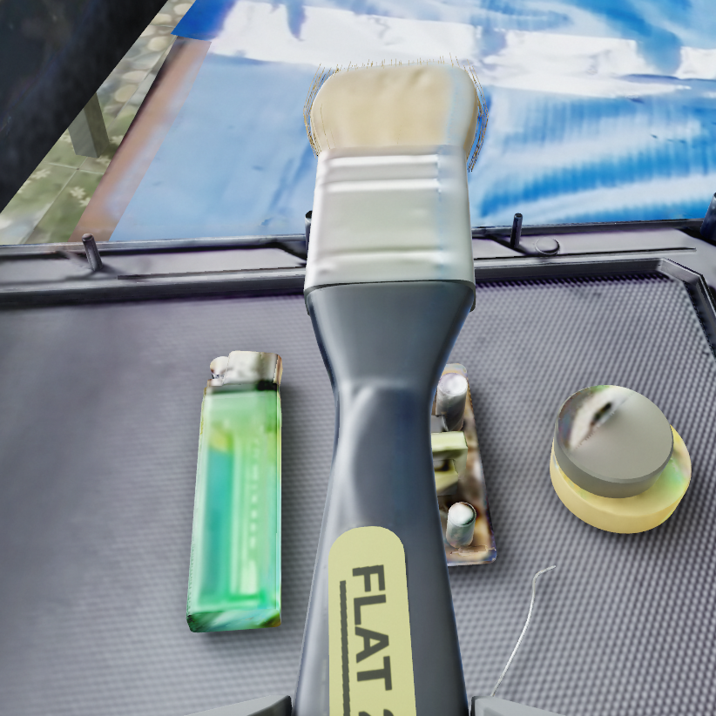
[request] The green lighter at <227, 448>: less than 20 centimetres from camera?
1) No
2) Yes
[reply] 1)
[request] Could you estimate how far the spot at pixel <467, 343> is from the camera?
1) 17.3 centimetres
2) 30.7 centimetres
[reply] 2)
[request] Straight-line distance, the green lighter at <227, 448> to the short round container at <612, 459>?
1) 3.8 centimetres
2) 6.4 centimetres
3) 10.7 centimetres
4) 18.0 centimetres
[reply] 3)
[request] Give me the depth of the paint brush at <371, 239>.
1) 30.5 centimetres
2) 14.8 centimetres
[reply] 2)
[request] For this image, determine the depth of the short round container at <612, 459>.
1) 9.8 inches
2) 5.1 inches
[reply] 1)
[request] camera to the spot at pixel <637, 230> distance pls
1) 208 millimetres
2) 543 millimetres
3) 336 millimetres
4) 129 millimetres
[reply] 3)
